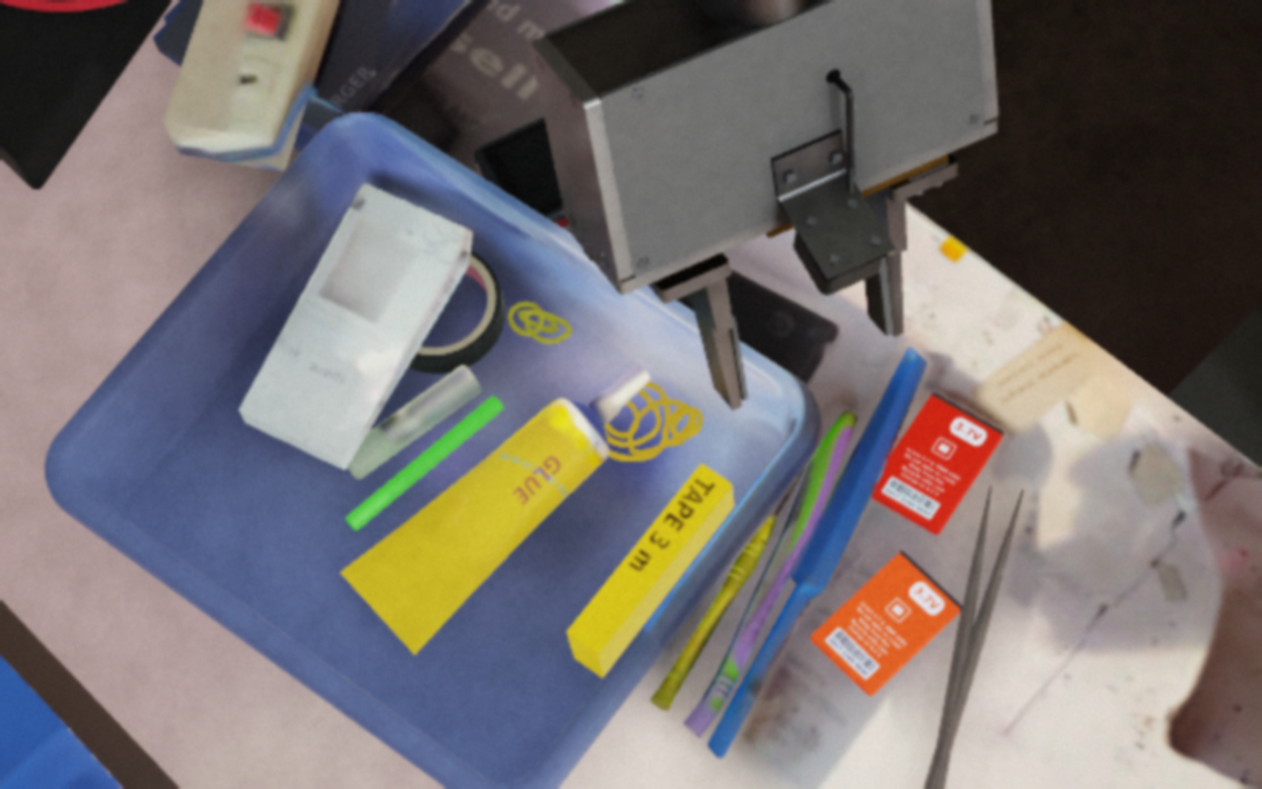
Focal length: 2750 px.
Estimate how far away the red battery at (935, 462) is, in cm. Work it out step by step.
Physical size ≈ 5.2 cm
Edges: (901, 515), (969, 412)
Size in pixels = √((969 − 901)² + (515 − 412)²) = 123 px
Distance = focal length × physical size / size in pixels = 2750 × 5.2 / 123 = 116.3 cm
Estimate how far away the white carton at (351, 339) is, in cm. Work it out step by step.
Physical size ≈ 11.4 cm
Edges: (294, 445), (423, 209)
Size in pixels = √((423 − 294)² + (445 − 209)²) = 269 px
Distance = focal length × physical size / size in pixels = 2750 × 11.4 / 269 = 116.5 cm
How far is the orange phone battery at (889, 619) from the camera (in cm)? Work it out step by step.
Physical size ≈ 5.2 cm
Edges: (839, 668), (932, 579)
Size in pixels = √((932 − 839)² + (668 − 579)²) = 129 px
Distance = focal length × physical size / size in pixels = 2750 × 5.2 / 129 = 110.9 cm
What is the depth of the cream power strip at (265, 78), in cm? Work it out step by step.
Physical size ≈ 5.4 cm
Edges: (185, 53), (309, 93)
Size in pixels = √((309 − 185)² + (93 − 53)²) = 130 px
Distance = focal length × physical size / size in pixels = 2750 × 5.4 / 130 = 114.2 cm
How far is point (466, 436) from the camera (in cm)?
113.3
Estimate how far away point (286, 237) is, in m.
1.14
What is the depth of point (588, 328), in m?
1.15
